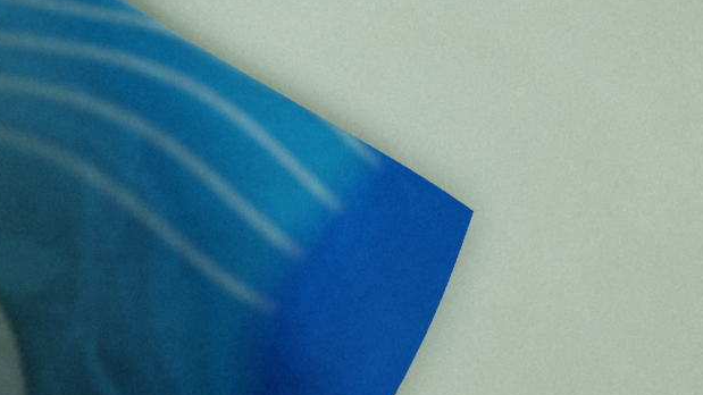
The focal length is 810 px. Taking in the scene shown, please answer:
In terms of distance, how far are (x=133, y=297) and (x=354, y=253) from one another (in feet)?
0.08

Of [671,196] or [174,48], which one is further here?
[671,196]

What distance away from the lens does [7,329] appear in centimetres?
7.1

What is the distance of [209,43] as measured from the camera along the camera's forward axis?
0.09 meters

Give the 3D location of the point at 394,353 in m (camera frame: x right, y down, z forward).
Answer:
(0.005, 0.017, 0.087)

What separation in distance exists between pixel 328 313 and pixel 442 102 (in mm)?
32

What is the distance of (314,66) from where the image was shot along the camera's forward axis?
96mm

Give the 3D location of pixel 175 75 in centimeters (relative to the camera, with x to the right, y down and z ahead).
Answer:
(-1.7, -1.2, 7.8)

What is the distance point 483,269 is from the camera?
0.344ft

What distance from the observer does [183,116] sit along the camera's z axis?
0.254 feet

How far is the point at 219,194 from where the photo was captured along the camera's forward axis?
0.08 meters

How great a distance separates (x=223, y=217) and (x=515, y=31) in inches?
1.88

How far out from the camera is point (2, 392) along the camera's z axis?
2.84 inches

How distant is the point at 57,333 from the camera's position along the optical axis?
7.3 centimetres

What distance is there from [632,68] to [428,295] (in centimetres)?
4.6

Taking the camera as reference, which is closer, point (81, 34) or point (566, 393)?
point (81, 34)

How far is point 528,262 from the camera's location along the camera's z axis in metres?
0.11

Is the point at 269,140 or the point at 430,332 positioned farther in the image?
the point at 430,332

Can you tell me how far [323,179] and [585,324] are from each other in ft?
0.16

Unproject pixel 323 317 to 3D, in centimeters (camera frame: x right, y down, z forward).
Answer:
(-0.3, 1.3, 8.5)
